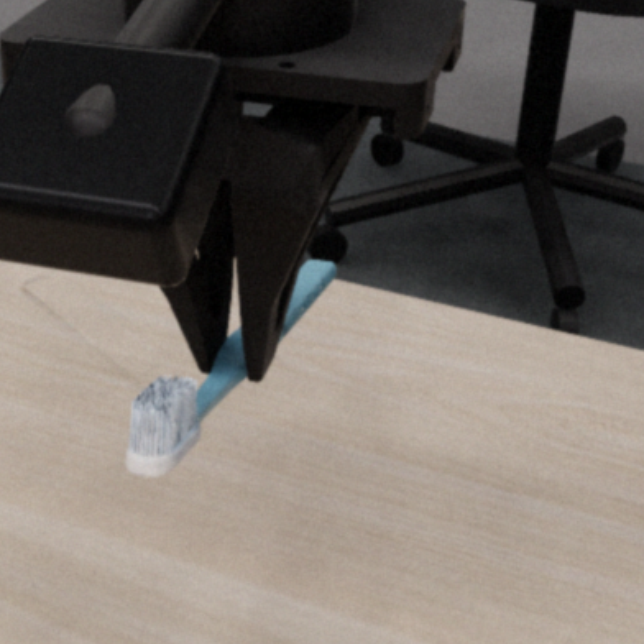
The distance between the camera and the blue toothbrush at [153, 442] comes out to 29.7 cm.
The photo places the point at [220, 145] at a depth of 24.7 cm.
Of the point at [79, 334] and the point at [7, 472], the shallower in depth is the point at [7, 472].
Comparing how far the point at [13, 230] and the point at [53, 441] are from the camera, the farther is the point at [53, 441].
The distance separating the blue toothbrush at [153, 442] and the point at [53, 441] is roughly 17.2 cm.
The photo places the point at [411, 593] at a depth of 40.4 cm.
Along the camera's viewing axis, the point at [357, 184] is 211.9 cm out.
